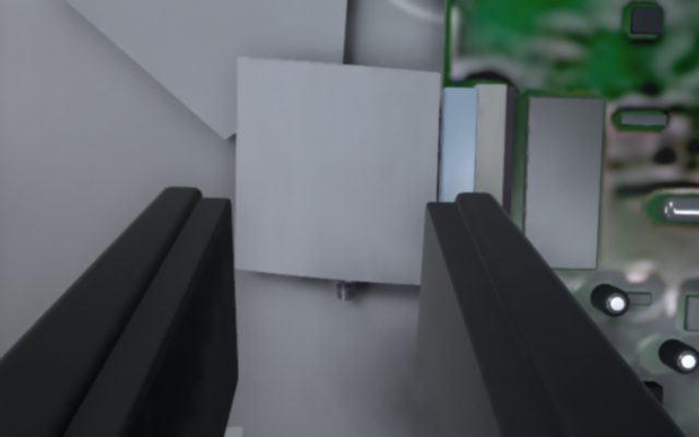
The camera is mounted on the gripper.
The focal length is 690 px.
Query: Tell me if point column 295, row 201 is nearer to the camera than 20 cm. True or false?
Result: True
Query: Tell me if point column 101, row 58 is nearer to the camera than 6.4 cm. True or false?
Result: False
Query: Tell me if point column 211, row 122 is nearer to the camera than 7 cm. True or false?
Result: False
